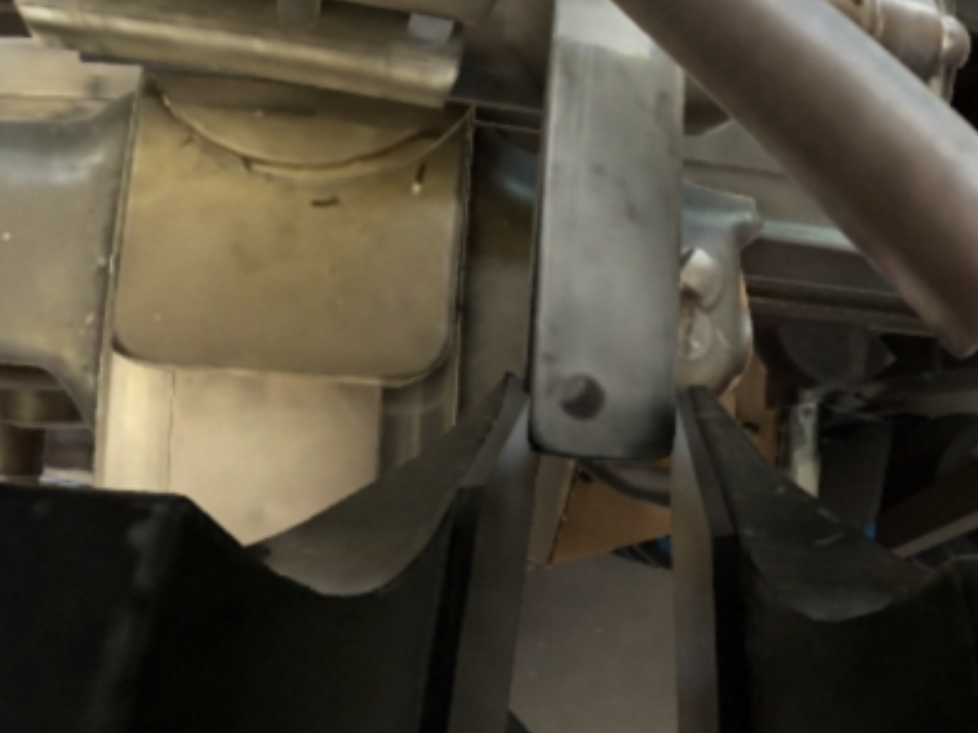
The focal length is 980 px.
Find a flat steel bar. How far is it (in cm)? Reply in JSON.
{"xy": [626, 258], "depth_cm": 14.0}
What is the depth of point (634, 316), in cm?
14.0
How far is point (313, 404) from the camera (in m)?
0.21
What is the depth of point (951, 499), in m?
0.81
